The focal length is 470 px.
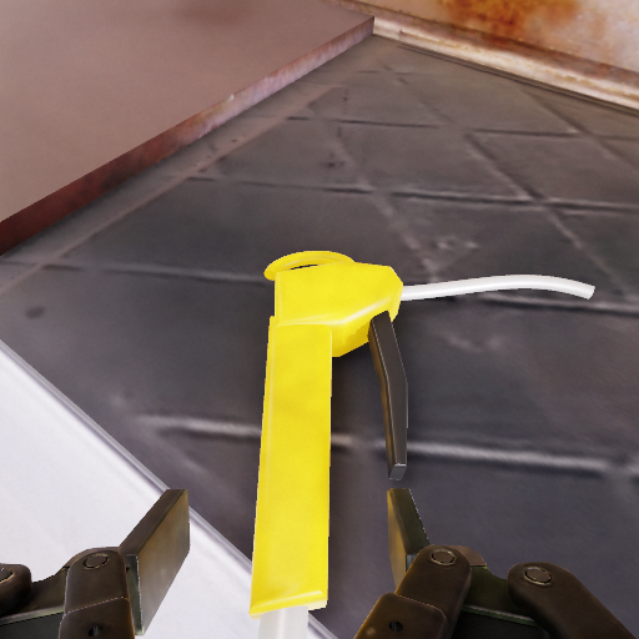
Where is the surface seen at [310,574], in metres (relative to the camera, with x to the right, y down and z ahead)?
(-0.003, 0.078, 0.144)

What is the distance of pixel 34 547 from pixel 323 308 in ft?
0.63

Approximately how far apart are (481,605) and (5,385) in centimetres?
24.3

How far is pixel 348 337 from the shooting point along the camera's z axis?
0.21m

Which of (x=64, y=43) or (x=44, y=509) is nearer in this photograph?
(x=44, y=509)

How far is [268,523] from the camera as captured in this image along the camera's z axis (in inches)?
6.01

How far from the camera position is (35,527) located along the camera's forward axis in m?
0.23

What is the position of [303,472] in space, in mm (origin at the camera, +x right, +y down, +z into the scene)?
(-5, 53, 163)

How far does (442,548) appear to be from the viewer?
10.7 cm

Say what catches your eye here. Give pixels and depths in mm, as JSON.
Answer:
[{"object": "yellow air blow gun", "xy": [301, 327], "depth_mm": 202}]

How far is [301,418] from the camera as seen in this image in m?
0.18

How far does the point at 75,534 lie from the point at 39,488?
3.0cm

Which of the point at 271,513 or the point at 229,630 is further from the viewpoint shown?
the point at 229,630

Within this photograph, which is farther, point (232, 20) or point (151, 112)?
point (232, 20)

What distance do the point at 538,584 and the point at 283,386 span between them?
0.360 ft

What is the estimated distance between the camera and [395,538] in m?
0.13

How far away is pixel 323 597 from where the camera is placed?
0.14m

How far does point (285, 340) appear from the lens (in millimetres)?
198
